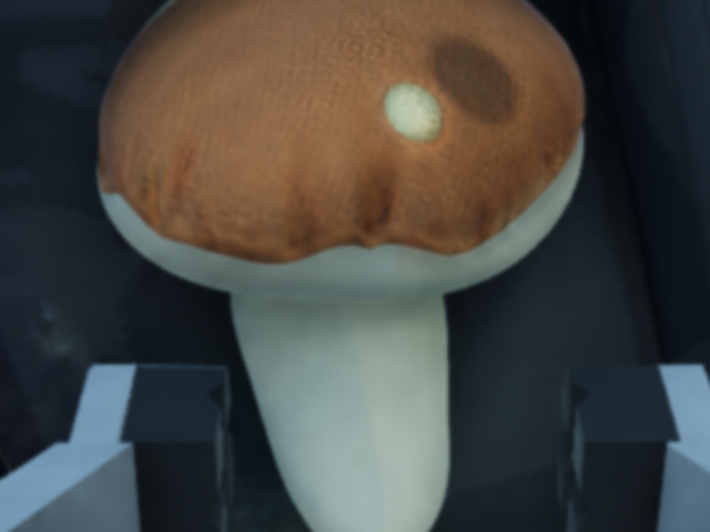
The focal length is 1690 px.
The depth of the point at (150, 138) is 16.6 cm.
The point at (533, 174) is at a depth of 16.8 cm.
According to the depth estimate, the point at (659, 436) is 16.6 cm from the camera.
